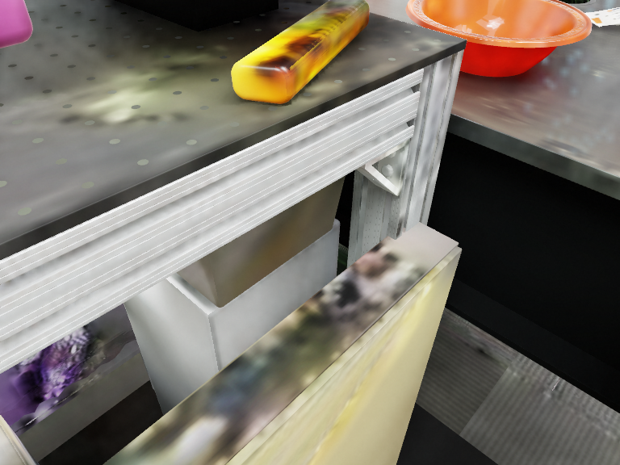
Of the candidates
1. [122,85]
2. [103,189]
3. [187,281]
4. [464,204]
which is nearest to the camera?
[103,189]

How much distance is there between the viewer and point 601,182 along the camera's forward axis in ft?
1.202

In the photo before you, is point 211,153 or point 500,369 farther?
point 500,369

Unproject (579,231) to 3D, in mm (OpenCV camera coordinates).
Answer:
(247, -1, 448)

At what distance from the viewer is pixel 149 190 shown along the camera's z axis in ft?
0.683

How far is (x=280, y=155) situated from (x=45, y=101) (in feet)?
0.421

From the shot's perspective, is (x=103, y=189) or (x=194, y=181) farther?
(x=194, y=181)

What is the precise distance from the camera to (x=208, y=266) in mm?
391

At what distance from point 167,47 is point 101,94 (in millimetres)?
76

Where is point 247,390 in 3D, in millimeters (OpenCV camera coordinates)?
(-39, 99, 307)

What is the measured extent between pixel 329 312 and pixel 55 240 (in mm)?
209

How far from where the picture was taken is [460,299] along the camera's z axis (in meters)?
0.558

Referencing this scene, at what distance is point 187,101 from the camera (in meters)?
0.262

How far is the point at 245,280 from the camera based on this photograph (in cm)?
44.1

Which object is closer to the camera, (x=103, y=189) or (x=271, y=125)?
(x=103, y=189)

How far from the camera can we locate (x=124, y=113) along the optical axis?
0.251m

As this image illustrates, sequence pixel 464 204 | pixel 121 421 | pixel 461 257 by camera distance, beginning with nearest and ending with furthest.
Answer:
pixel 464 204 → pixel 461 257 → pixel 121 421

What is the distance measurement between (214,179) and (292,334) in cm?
14.8

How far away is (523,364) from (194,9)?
3.485 ft

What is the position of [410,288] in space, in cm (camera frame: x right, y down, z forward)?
(7.7, 4.3, 37.4)

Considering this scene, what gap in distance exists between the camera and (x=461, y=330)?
1.183 metres

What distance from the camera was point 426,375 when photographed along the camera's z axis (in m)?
1.086

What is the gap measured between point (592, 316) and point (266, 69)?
41.5 centimetres
